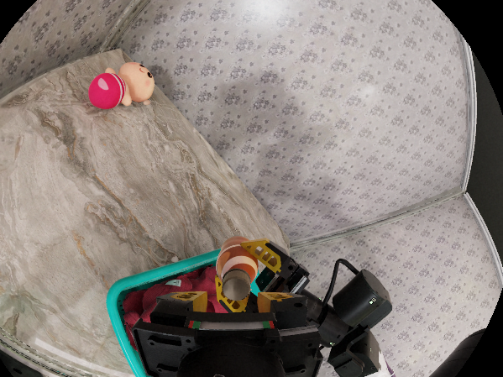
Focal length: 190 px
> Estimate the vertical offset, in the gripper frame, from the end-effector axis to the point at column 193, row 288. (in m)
The gripper should go 0.083 m down.
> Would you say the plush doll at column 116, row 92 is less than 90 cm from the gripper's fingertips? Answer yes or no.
Yes
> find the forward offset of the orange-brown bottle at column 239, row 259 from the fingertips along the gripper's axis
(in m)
That'd be 0.048 m.
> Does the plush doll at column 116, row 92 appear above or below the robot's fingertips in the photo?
The plush doll at column 116, row 92 appears above the robot's fingertips in the photo.
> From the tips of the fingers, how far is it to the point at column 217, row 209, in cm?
Around 41.6 cm to the point at column 217, row 209.
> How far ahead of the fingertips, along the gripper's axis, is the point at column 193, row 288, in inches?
7.0 in from the fingertips.
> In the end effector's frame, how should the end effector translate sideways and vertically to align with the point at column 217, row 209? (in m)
Shift 0.048 m left and 0.063 m up.
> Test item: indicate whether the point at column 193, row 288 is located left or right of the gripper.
Left, no doubt.
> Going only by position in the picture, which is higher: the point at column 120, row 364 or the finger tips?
The finger tips are higher in the picture.
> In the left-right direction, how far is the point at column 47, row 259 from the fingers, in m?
Maybe 0.293 m left.
